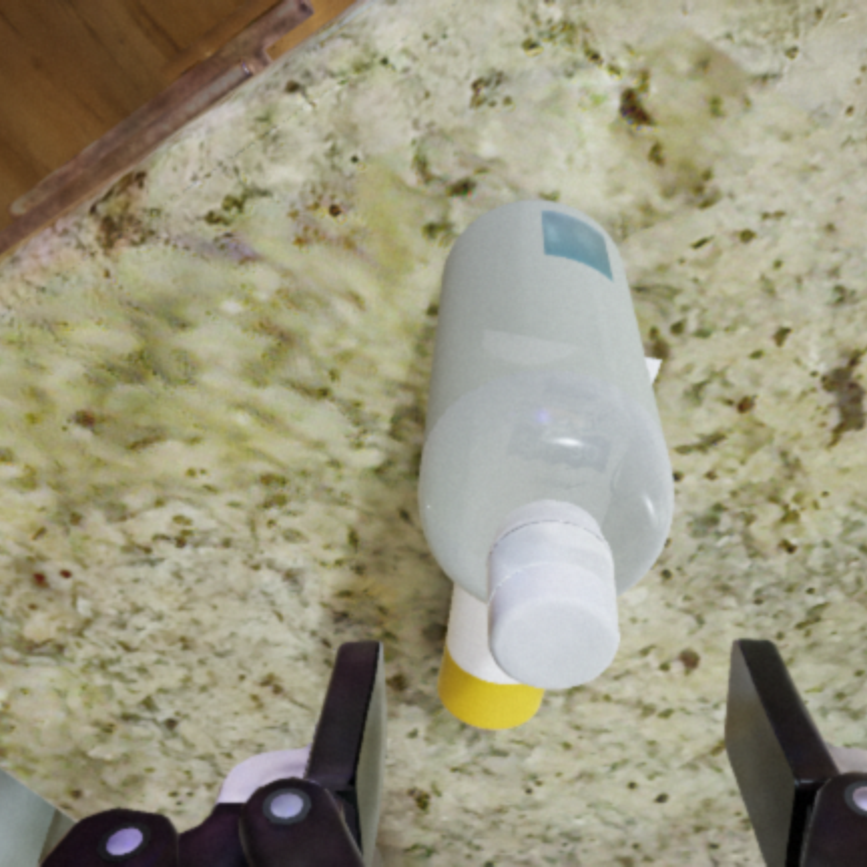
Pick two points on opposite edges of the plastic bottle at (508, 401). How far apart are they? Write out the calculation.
True span ≈ 5.3 cm
Edge pixels: (427, 405), (654, 395)
Span in pixels = √((654 - 427)² + (405 - 395)²) = 227 px
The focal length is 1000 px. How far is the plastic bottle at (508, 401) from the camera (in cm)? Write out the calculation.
Distance from the camera = focal length × true span / span in pixels = 1000 × 5.3 / 227 = 23.3 cm
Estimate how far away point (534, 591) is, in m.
0.186
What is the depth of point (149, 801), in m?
0.477
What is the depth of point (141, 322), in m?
0.333
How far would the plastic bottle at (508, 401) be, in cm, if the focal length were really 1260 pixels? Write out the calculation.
Distance from the camera = focal length × true span / span in pixels = 1260 × 5.3 / 227 = 29.4 cm
